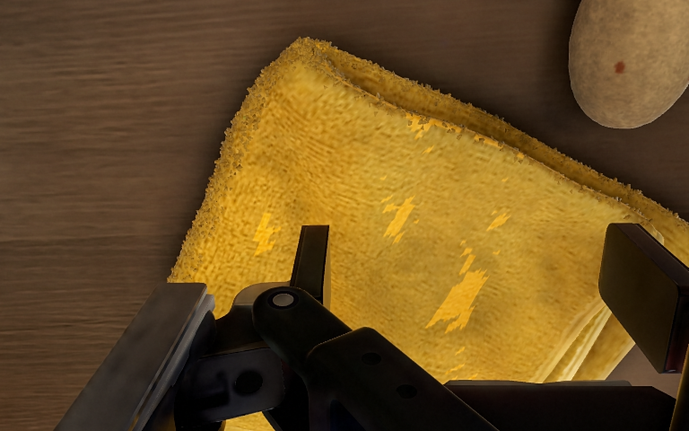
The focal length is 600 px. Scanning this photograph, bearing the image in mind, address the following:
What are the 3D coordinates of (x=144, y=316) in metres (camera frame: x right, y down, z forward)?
(-0.034, 0.017, 0.104)

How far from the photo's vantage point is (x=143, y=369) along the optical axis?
91mm

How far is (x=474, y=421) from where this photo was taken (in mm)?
79

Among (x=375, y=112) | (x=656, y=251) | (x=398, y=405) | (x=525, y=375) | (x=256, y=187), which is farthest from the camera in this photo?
(x=525, y=375)

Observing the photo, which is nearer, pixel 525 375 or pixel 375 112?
pixel 375 112

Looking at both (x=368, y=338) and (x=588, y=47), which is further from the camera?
(x=588, y=47)

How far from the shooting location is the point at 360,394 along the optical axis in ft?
0.280

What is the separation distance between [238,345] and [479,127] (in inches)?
5.36

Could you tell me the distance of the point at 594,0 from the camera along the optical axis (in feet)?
0.615

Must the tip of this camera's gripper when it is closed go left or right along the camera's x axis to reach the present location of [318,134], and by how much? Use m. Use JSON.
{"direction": "left", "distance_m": 0.041}

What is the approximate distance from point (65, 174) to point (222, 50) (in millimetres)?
79

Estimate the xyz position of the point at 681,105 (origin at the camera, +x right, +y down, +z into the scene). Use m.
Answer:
(0.123, -0.040, 0.221)

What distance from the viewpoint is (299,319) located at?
0.110 metres

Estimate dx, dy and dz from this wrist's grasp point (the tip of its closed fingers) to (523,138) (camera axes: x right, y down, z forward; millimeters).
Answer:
(32, -35, 49)

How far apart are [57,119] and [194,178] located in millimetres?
53

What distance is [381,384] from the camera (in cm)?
8.6

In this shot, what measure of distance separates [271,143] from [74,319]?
0.125m

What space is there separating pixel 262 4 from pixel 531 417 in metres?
0.167

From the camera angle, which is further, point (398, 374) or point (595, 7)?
point (595, 7)

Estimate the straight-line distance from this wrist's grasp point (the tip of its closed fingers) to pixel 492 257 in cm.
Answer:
6.2

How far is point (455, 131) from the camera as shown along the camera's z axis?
199mm

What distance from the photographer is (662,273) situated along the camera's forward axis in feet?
0.427

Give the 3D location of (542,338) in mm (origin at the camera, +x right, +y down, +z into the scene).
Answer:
(78, 48, 239)

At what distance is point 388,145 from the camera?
0.634ft

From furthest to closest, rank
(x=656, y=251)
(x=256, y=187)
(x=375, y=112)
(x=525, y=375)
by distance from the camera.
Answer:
(x=525, y=375)
(x=256, y=187)
(x=375, y=112)
(x=656, y=251)

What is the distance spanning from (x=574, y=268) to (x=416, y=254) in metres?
0.060

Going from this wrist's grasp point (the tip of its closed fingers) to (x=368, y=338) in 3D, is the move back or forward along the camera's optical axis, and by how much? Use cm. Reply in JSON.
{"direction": "back", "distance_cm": 7.4}
